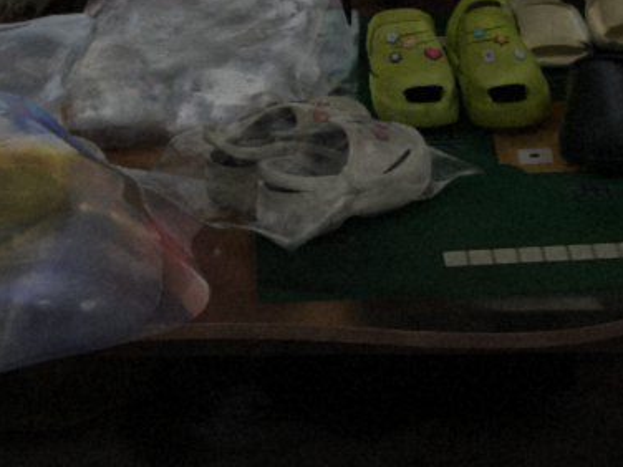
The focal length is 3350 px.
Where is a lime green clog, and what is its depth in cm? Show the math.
Position in the image: (410, 93)
Edge pixels: (369, 75), (448, 62)
Span in pixels = sqrt((448 - 369)^2 + (75 - 62)^2) = 80 px
Actual span ≈ 11.2 cm
Distance = focal length * actual span / span in pixels = 3350 * 11.2 / 80 = 469.0 cm
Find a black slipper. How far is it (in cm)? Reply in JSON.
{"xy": [603, 120], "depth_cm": 432.1}
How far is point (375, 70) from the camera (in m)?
4.51
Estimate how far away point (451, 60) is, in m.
4.62
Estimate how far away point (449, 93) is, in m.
4.46
